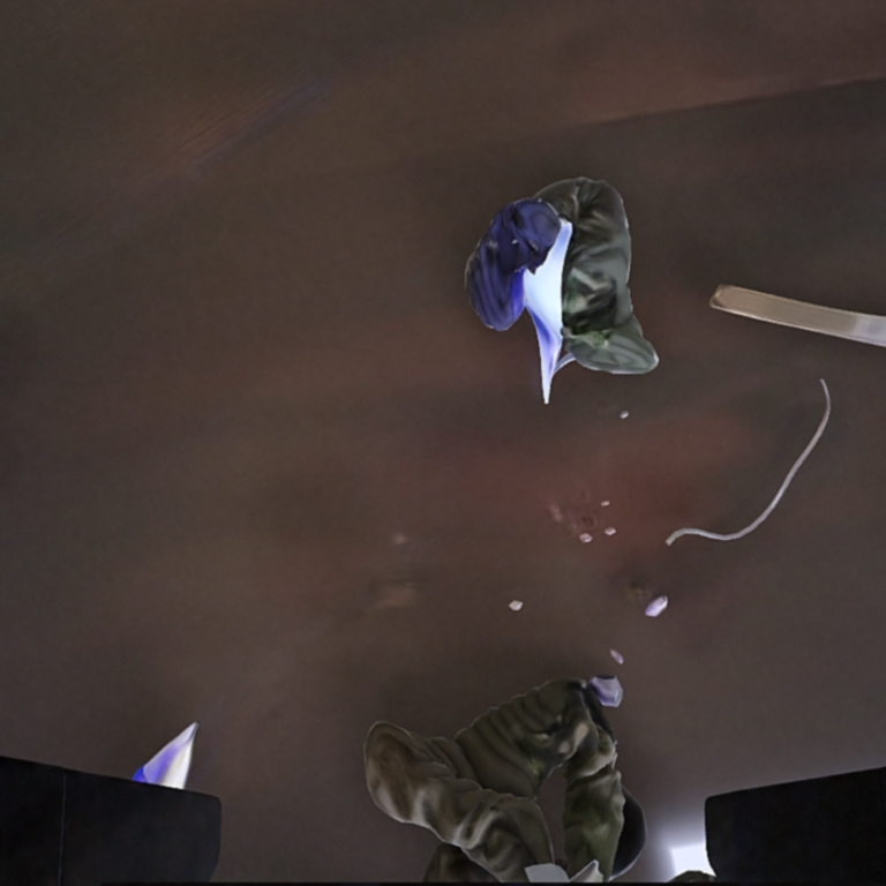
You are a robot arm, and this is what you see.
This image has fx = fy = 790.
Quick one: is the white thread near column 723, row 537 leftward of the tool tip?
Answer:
no
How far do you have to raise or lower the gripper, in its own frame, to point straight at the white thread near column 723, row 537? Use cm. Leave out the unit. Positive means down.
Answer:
-5
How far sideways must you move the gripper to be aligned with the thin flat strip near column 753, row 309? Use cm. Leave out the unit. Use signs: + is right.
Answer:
7
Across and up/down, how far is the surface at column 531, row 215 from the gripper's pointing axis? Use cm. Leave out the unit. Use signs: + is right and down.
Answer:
(1, -12)
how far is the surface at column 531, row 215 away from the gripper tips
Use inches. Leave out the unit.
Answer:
5
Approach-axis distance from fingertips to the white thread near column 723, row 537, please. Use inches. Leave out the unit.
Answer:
2
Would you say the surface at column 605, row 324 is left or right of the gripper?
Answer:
right
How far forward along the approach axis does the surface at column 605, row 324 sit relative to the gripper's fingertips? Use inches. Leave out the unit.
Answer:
1
